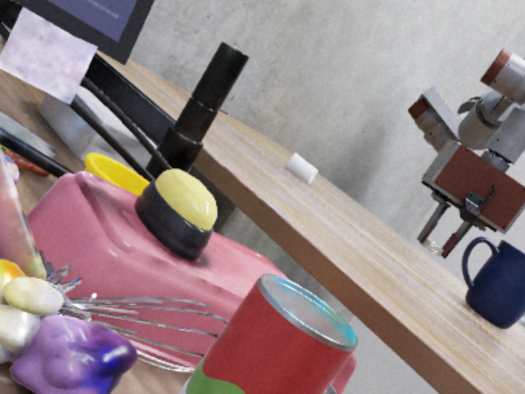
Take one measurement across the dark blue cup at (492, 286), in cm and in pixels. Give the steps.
Real span ≈ 10.7 cm
Endpoints: (476, 312), (518, 249)
Span in pixels = √((518 − 476)² + (312 − 249)²) = 76 px
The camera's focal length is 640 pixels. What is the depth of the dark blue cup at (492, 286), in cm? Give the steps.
Depth = focal length × real span ÷ span in pixels = 640 × 10.7 ÷ 76 = 90.1 cm
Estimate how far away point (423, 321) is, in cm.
61.4
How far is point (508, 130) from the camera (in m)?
1.035
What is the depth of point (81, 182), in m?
0.469
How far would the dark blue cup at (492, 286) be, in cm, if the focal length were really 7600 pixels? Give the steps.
Depth = focal length × real span ÷ span in pixels = 7600 × 10.7 ÷ 76 = 1070.0 cm
